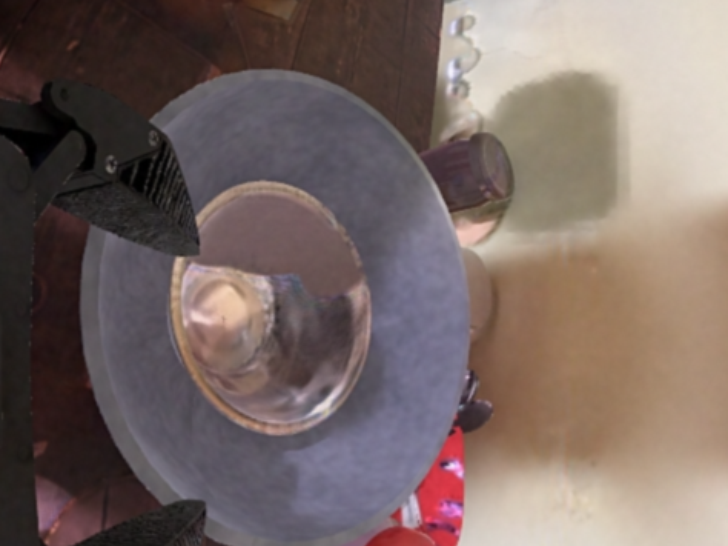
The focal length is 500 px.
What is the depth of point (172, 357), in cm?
36.4
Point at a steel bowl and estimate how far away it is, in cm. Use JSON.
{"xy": [306, 289], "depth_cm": 42.8}
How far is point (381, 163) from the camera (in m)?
0.400
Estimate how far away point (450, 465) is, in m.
0.475
